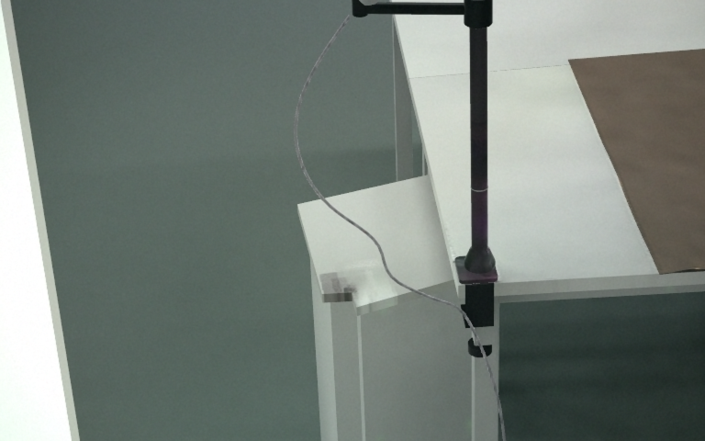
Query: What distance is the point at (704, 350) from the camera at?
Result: About 3.68 m.
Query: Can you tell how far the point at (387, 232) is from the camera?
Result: About 2.93 m.
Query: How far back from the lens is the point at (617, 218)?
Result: About 2.75 m.
